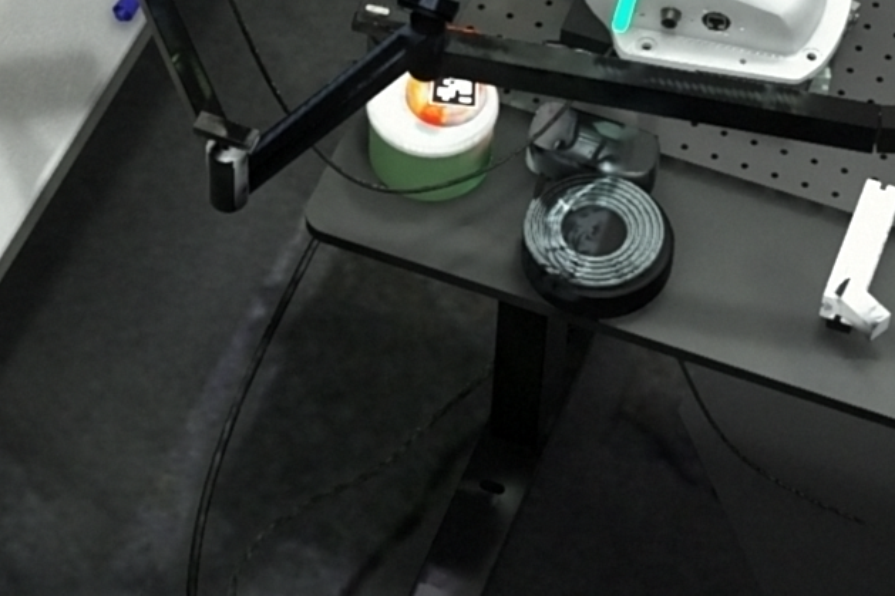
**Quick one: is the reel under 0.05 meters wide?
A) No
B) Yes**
A

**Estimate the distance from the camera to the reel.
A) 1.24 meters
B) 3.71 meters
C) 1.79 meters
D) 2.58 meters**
D

